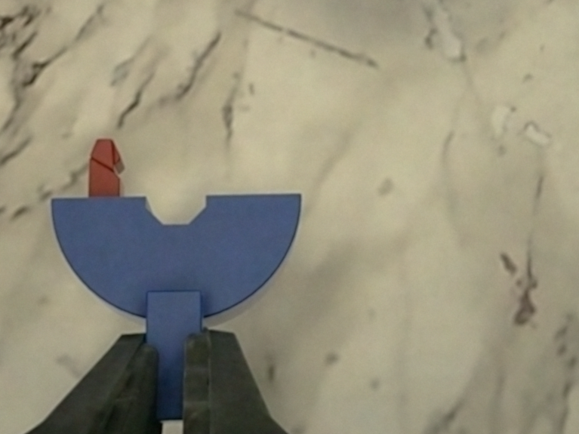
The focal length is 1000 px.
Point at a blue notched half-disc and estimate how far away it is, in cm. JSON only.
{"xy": [151, 257], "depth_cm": 14.8}
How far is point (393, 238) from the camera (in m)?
0.200
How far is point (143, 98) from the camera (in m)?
0.211
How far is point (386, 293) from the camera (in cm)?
19.6
